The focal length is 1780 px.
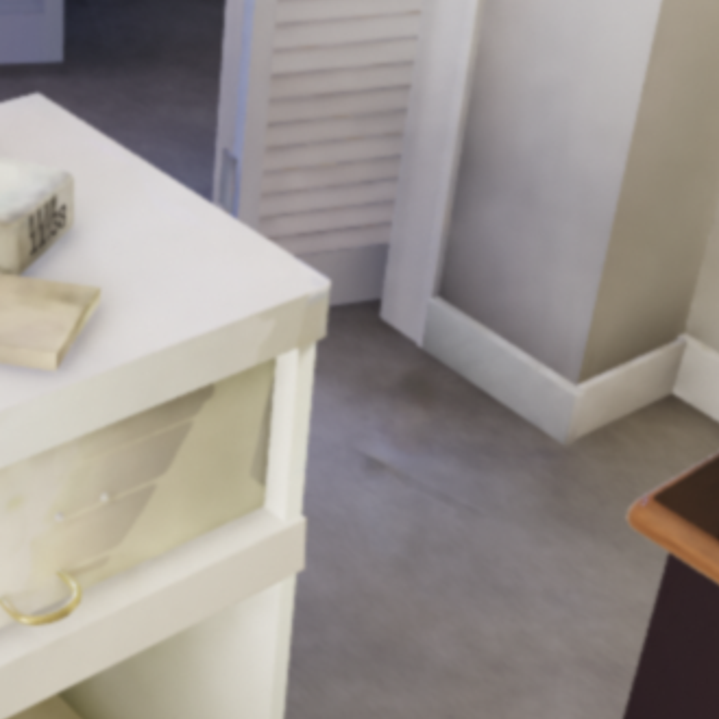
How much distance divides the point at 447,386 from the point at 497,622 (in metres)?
0.463

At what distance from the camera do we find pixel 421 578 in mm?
2015

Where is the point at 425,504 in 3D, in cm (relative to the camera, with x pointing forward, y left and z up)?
(213.3, -7.9, -17.3)

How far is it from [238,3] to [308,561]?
69.2 centimetres

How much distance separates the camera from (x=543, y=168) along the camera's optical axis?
2180 mm

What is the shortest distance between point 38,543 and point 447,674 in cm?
82.7

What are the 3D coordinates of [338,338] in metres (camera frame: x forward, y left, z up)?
(2.423, 0.029, 0.028)

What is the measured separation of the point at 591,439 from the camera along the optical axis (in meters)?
2.287

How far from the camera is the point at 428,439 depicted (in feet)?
7.374

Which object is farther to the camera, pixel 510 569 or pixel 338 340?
pixel 338 340

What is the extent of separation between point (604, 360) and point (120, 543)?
1.166 meters

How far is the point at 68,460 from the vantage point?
1.131 metres

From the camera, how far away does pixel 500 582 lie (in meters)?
2.025

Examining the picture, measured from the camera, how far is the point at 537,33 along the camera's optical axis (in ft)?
6.970

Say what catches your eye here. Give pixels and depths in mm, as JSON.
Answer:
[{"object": "tan book", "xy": [38, 336], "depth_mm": 1084}]

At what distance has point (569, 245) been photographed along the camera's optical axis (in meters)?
2.185

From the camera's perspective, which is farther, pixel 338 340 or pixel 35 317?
pixel 338 340
